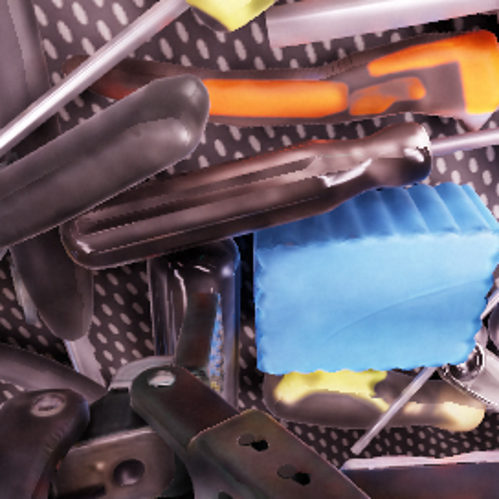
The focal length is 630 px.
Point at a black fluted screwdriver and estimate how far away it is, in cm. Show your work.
Position in the image: (259, 186)
Edges: (409, 121), (424, 179)
Span in pixels = √((424 − 409)² + (179 − 121)²) = 60 px
Physical span ≈ 1.5 cm
Depth = focal length × physical span ÷ span in pixels = 630 × 1.5 ÷ 60 = 15.8 cm
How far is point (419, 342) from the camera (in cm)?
17.8
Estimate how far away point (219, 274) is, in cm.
16.8
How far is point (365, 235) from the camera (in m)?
0.157
